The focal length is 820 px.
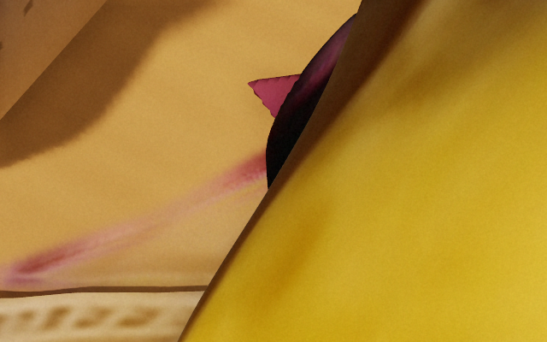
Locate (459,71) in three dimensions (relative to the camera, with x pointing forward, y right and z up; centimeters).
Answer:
(11.4, 2.6, 1.4)

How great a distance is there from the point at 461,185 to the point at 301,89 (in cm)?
10.6

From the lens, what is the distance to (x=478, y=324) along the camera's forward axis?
0.073 m

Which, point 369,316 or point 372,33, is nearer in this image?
point 369,316

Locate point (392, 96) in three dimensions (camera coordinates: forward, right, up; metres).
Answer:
(0.123, 0.018, 0.011)

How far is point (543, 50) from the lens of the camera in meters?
0.100

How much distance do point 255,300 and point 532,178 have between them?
0.039 meters

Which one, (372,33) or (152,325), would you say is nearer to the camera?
(372,33)

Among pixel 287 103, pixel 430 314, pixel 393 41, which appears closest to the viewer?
pixel 430 314

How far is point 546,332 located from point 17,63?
155mm

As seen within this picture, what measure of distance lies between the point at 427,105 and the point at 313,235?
24 millimetres

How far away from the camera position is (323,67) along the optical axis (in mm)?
188

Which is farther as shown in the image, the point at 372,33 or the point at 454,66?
the point at 372,33

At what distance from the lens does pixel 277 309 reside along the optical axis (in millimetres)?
100

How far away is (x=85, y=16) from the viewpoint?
0.747 feet

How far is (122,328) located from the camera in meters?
0.201

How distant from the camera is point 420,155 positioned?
99 mm

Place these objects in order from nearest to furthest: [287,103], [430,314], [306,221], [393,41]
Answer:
1. [430,314]
2. [306,221]
3. [393,41]
4. [287,103]

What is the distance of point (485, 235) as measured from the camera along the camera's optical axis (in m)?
0.078

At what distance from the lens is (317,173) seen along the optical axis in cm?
11.7

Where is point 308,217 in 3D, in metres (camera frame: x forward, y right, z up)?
(0.108, 0.005, -0.006)

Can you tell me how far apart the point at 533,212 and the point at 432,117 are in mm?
31
